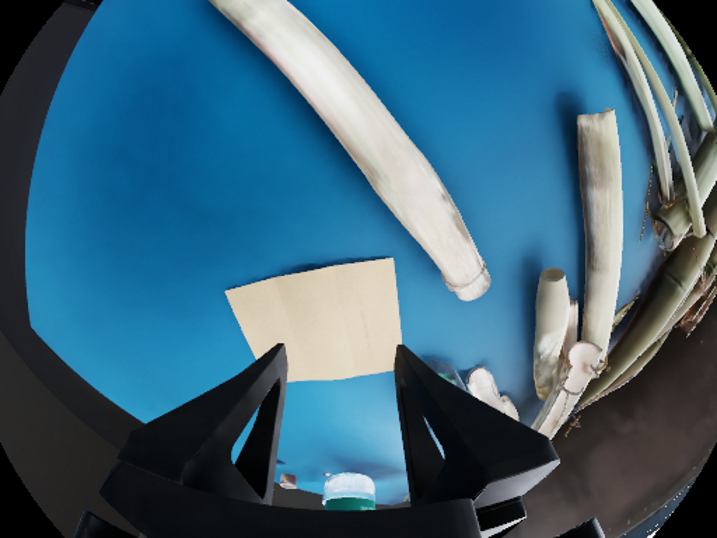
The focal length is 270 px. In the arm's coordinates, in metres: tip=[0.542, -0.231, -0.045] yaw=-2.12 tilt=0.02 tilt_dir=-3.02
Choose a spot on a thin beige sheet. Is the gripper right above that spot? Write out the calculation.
Thin beige sheet: pixel (363, 304)
Going straight down, the gripper lands at: (341, 300)
Offset right in the image ~ 0.012 m
Offset up in the image ~ -0.003 m
Image right, in the arm's axes = (cos(yaw), sin(yaw)) = (cos(-2.12), sin(-2.12)) = (-0.522, -0.853)
Image up, in the arm's axes = (-sin(yaw), cos(yaw)) = (0.853, -0.522)
Move = offset right * image right + offset up * image up = 0.012 * (-0.522, -0.853) + (-0.003) * (0.853, -0.522) = (-0.009, -0.009) m
New position = tip + move = (0.542, -0.231) + (-0.009, -0.009) = (0.533, -0.240) m
Distance to move = sqrt((-0.009)**2 + (-0.009)**2) = 0.013 m
Lined up (within 0.02 m)? 0.013 < 0.02, so yes
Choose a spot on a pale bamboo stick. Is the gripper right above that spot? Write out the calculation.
Pale bamboo stick: pixel (608, 178)
Going straight down, the gripper lands at: (341, 300)
Offset right in the image ~ 0.140 m
Offset up in the image ~ 0.087 m
Image right, in the arm's axes = (cos(yaw), sin(yaw)) = (cos(-2.12), sin(-2.12)) = (-0.522, -0.853)
Image up, in the arm's axes = (-sin(yaw), cos(yaw)) = (0.853, -0.522)
Move = offset right * image right + offset up * image up = 0.140 * (-0.522, -0.853) + 0.087 * (0.853, -0.522) = (0.001, -0.165) m
New position = tip + move = (0.542, -0.231) + (0.001, -0.165) = (0.543, -0.396) m
Distance to move = sqrt(0.001**2 + (-0.165)**2) = 0.165 m
Lined up (within 0.02 m)? 0.165 >= 0.02, so no
